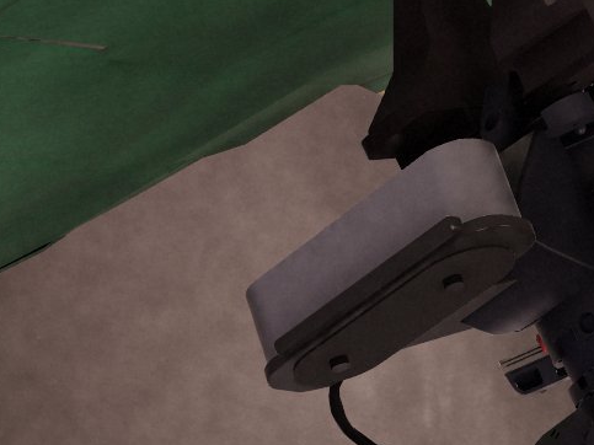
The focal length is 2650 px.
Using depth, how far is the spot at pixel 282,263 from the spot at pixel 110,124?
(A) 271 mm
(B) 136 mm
A
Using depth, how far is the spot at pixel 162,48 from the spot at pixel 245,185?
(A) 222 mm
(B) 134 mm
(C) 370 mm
C
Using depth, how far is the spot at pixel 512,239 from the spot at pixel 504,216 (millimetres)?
9 mm
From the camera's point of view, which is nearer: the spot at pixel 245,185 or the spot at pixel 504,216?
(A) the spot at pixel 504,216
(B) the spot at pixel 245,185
A
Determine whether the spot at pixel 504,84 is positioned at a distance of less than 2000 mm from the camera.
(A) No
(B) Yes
B
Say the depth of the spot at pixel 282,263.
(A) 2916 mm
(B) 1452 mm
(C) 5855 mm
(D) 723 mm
D
